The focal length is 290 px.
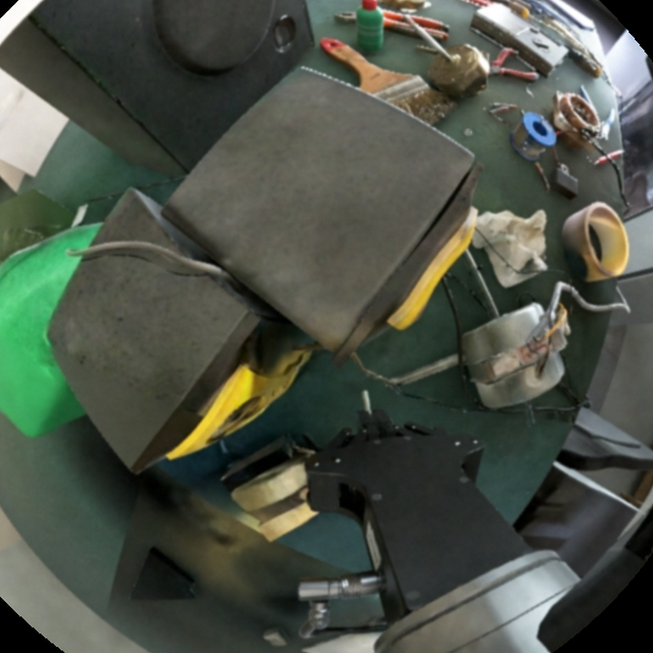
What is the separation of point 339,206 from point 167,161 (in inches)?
9.30

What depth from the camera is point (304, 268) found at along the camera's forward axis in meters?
0.106

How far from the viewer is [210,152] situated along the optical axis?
110 mm

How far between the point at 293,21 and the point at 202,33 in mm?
158

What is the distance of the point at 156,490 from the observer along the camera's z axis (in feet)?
0.934

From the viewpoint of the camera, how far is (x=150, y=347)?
0.110 m

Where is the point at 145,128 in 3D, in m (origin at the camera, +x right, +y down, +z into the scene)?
(-0.145, -0.159, 0.163)

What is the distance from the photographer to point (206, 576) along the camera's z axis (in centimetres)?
27.9

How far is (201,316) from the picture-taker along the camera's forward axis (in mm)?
108

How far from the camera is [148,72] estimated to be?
0.128 metres

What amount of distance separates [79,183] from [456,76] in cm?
55.5

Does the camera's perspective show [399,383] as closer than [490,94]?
Yes

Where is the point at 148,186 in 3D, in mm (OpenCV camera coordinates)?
(-188, -147, 243)

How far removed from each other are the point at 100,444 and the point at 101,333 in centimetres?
31.2

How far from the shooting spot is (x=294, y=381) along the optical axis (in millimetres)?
275

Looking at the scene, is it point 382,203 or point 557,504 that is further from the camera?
point 557,504

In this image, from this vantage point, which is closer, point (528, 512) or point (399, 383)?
point (399, 383)
